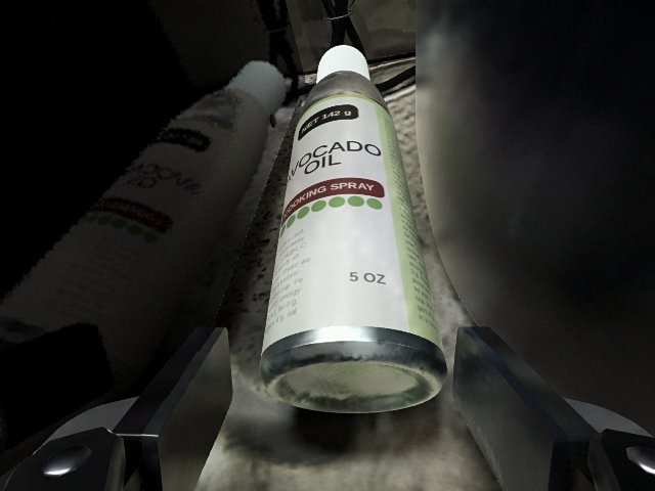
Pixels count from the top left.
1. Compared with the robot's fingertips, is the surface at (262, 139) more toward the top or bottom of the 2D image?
top
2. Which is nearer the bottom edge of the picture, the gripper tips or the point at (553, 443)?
the point at (553, 443)
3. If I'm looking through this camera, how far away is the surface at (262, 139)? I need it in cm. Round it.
16
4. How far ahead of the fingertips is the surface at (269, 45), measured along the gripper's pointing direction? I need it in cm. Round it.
11
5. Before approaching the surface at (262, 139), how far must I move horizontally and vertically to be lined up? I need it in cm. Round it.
left 4 and up 7
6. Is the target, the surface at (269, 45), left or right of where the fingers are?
left
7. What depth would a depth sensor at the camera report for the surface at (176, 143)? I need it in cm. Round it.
10
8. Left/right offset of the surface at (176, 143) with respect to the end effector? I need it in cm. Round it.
left 5
